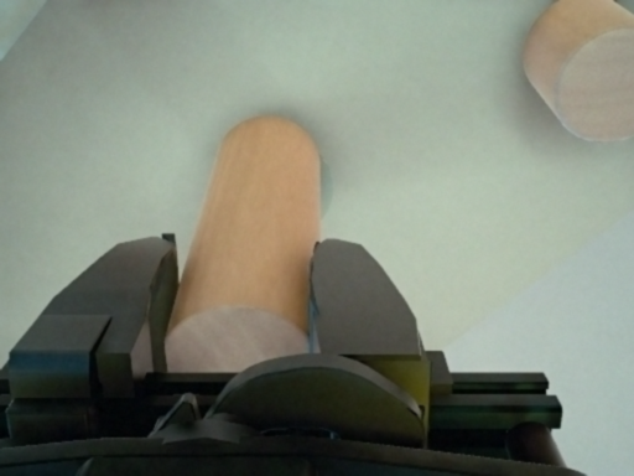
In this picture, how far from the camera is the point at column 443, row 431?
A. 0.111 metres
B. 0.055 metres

A

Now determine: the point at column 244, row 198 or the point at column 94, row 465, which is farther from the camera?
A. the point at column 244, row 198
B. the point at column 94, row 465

A

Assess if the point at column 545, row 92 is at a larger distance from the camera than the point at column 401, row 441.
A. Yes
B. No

A

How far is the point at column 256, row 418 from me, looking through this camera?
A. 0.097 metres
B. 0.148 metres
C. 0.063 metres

A

